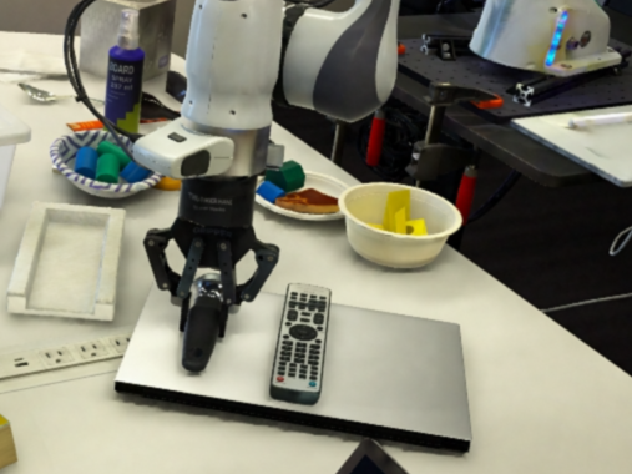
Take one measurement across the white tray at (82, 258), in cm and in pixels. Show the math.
Actual span ≈ 11.3 cm
Opposite edges: (17, 256), (119, 265)
Apparent span = √((119 - 17)² + (265 - 256)²) = 102 px
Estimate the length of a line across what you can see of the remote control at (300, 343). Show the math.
Actual span ≈ 4.8 cm
Opposite edges: (278, 340), (325, 348)
Apparent span = √((325 - 278)² + (348 - 340)²) = 48 px
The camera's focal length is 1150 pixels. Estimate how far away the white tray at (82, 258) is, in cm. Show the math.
Distance = focal length × actual span / apparent span = 1150 × 11.3 / 102 = 127.4 cm
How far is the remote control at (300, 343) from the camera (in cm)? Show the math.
Distance = focal length × actual span / apparent span = 1150 × 4.8 / 48 = 115.0 cm
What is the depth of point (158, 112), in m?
1.726
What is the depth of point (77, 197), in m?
1.495
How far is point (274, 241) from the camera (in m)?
1.451
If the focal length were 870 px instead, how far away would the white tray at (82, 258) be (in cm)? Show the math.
Distance = focal length × actual span / apparent span = 870 × 11.3 / 102 = 96.4 cm
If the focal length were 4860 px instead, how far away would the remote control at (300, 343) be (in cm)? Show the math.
Distance = focal length × actual span / apparent span = 4860 × 4.8 / 48 = 486.0 cm
